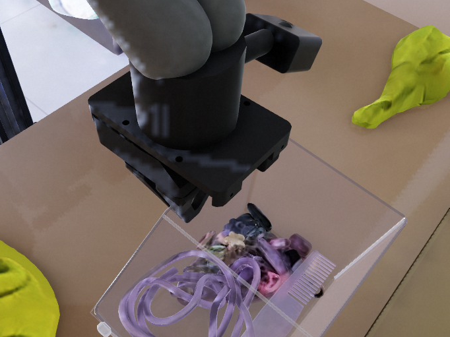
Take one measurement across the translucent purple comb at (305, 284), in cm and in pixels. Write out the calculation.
Real size ≈ 2.4 cm
Edges: (292, 274), (315, 293)
Apparent size = √((315 - 292)² + (293 - 274)²) = 30 px
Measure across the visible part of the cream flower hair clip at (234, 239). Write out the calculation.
Real size ≈ 1.7 cm
Edges: (229, 234), (243, 248)
Apparent size = √((243 - 229)² + (248 - 234)²) = 20 px
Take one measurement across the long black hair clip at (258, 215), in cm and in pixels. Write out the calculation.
Real size ≈ 3.3 cm
Edges: (247, 204), (271, 228)
Apparent size = √((271 - 247)² + (228 - 204)²) = 34 px
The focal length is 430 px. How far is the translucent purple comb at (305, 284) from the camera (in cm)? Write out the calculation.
Distance from the camera = focal length · real size / apparent size = 430 · 2.4 / 30 = 34.4 cm
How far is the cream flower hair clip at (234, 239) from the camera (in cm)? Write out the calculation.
Distance from the camera = focal length · real size / apparent size = 430 · 1.7 / 20 = 36.5 cm
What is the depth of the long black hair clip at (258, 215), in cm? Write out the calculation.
Distance from the camera = focal length · real size / apparent size = 430 · 3.3 / 34 = 41.7 cm
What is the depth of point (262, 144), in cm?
23.0
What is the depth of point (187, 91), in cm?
19.5
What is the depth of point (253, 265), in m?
0.359
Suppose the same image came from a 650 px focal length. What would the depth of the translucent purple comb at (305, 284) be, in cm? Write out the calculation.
Distance from the camera = focal length · real size / apparent size = 650 · 2.4 / 30 = 52.0 cm
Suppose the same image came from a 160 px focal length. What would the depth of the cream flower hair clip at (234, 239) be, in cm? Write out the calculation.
Distance from the camera = focal length · real size / apparent size = 160 · 1.7 / 20 = 13.6 cm
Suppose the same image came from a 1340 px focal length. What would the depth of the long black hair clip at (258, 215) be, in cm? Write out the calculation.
Distance from the camera = focal length · real size / apparent size = 1340 · 3.3 / 34 = 130.1 cm
